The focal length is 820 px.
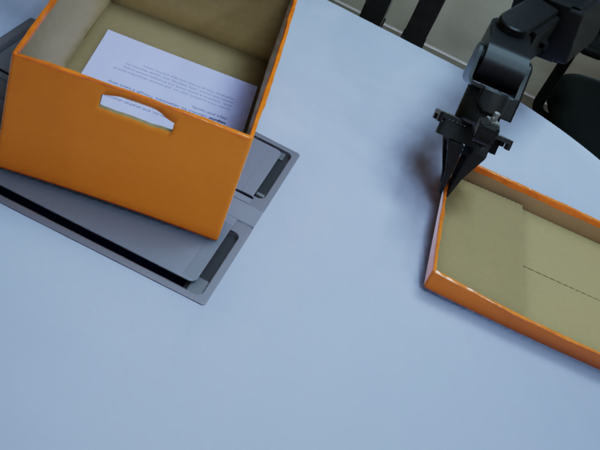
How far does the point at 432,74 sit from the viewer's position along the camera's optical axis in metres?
1.37

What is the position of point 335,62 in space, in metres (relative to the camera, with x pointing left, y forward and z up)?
(-0.057, 1.291, 0.255)

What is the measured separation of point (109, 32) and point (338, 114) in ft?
1.10

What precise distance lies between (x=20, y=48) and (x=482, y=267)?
591mm

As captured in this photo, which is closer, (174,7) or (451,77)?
(174,7)

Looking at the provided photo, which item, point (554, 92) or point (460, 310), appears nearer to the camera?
point (460, 310)

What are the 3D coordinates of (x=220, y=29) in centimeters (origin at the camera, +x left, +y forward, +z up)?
(11.3, 118.0, 28.0)

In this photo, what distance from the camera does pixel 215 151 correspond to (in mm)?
842

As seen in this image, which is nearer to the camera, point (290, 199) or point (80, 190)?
point (80, 190)

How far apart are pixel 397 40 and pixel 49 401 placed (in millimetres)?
920

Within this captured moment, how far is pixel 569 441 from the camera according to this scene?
88.9 cm

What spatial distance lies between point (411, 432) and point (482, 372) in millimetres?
138

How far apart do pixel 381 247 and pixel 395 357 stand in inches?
6.63

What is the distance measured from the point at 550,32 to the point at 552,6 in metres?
0.04

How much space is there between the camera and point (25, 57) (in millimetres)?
799

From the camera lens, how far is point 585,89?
6.882ft

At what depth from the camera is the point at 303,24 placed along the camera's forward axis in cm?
134.1

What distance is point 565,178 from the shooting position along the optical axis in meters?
1.28

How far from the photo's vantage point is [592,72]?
2.81m

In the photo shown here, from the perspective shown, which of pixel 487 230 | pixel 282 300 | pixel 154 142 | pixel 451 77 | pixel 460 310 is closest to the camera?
pixel 154 142

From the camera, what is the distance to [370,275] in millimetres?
971

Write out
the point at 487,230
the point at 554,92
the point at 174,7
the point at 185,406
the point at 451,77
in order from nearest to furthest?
the point at 185,406, the point at 487,230, the point at 174,7, the point at 451,77, the point at 554,92

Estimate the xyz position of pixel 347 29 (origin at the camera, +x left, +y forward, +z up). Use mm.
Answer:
(-81, 1380, 329)
